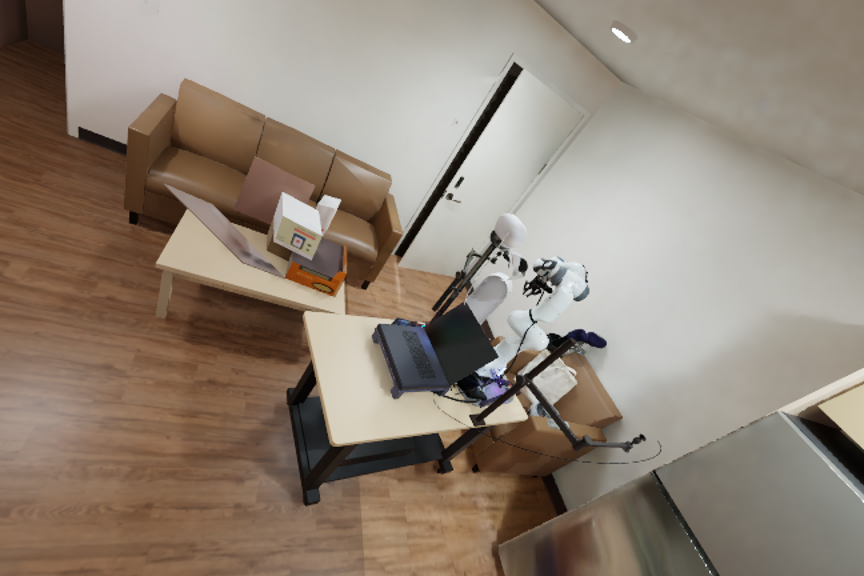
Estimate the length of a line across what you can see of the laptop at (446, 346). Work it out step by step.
Actual size ≈ 49.2 cm
Edge pixels: (388, 362), (486, 336)
Size in the image = sqrt((486 - 388)^2 + (362 - 336)^2) = 101 px
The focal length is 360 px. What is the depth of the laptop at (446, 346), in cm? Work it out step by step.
Depth = focal length * actual size / size in the image = 360 * 49.2 / 101 = 175.4 cm
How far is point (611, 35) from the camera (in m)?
2.21
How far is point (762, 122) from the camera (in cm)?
181.7
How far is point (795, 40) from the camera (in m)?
1.05
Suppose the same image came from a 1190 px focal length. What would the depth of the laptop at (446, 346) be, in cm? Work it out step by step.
Depth = focal length * actual size / size in the image = 1190 * 49.2 / 101 = 579.7 cm
